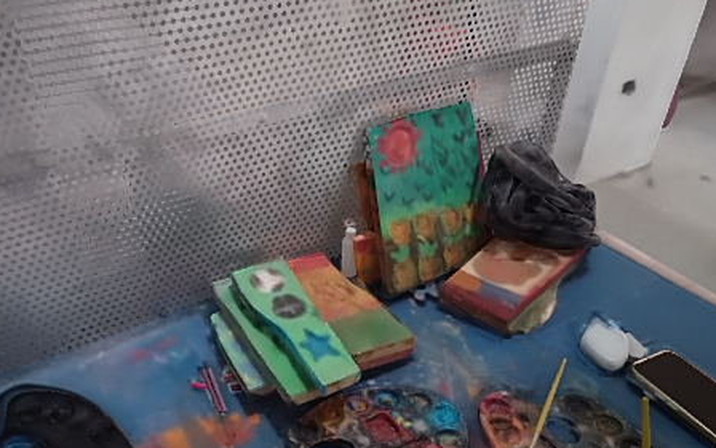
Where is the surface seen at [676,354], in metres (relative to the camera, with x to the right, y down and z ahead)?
(0.370, 0.157, 0.761)

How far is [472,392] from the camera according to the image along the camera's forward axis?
0.699m

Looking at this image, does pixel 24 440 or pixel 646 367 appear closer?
pixel 24 440

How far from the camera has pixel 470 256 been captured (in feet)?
2.927

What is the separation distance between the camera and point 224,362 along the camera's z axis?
70.4cm

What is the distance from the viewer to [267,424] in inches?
24.98

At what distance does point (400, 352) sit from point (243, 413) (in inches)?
7.98

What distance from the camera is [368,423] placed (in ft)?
2.111

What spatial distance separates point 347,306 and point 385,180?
7.12 inches

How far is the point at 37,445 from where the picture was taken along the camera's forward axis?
577 mm

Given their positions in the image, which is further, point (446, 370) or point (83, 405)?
point (446, 370)

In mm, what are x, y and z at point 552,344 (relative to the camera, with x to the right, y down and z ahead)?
(236, 153, 776)

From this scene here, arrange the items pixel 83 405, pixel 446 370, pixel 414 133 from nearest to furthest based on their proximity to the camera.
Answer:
1. pixel 83 405
2. pixel 446 370
3. pixel 414 133

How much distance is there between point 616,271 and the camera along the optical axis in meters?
0.913

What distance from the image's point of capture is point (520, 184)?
2.752ft

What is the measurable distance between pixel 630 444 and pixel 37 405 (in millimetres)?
642

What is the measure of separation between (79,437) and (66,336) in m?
0.177
